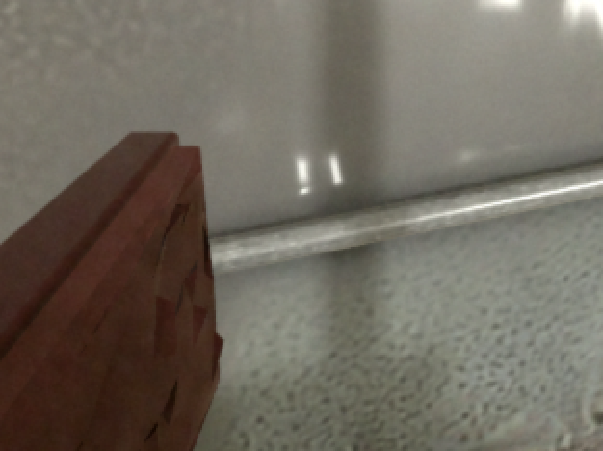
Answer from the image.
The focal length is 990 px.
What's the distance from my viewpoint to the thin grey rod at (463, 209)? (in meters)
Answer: 0.275 meters.
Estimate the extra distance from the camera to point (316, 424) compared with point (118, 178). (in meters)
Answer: 0.233 meters.
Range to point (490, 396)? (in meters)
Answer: 0.315 meters.
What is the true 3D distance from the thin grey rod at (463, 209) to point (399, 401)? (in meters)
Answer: 0.069 meters.
